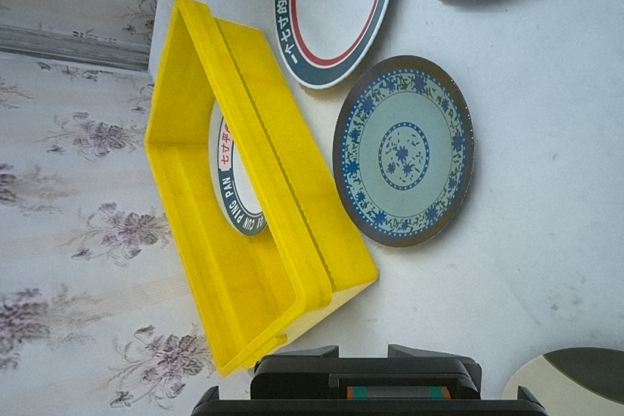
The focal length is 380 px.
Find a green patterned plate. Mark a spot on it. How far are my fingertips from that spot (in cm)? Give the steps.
Where the fingertips would meet: pixel (362, 357), depth ≈ 20.9 cm
Green patterned plate: pixel (395, 168), depth ≈ 33.8 cm
Forward = object depth − fingertip depth = 33.8 − 20.9 = 12.9 cm
Right of the fingertips ≈ 3.1 cm
Down from the fingertips ≈ -12.9 cm
Straight-line distance = √(forward² + right² + down²) = √(12.9² + 3.1² + (-12.9)²) = 18.5 cm
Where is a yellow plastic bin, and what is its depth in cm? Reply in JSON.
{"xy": [290, 191], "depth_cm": 36.1}
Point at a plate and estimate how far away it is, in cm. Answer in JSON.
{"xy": [218, 116], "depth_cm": 53.8}
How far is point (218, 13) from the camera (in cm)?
55.0
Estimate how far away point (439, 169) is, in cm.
30.3
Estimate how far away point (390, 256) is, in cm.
36.4
